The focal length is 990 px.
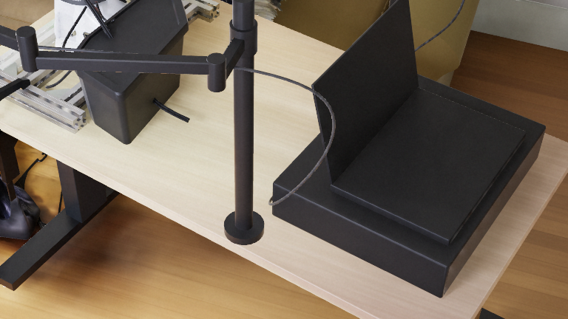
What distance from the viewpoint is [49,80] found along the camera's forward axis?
83.90 inches

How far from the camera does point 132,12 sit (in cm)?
205.4

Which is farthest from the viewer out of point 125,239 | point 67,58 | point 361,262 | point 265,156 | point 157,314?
point 125,239

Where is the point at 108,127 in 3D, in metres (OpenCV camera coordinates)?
(-0.356, -0.065, 2.000)

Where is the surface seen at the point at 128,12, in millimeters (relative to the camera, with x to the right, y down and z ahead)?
(-325, -308, 2056)

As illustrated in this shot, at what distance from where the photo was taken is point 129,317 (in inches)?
101.62

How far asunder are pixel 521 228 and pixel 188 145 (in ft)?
2.214

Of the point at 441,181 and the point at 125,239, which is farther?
the point at 125,239

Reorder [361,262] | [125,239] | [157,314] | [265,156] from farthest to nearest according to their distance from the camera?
1. [125,239]
2. [157,314]
3. [265,156]
4. [361,262]

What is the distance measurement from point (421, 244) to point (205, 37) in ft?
2.683

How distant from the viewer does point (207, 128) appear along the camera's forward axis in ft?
6.692

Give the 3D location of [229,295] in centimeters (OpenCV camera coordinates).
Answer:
(-14.6, 36.5, 265.0)

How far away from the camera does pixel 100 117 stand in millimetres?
1996

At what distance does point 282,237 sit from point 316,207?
10.1 centimetres

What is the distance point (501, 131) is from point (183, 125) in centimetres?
64.5

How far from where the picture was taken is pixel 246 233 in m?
1.811

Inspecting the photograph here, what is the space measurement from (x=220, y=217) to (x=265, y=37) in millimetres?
571

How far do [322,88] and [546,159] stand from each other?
1.900 ft

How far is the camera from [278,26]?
2299 mm

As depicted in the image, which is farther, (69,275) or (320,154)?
(69,275)

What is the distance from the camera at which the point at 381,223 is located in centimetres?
174.0

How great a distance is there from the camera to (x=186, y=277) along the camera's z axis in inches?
105.79

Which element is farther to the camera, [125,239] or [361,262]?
[125,239]
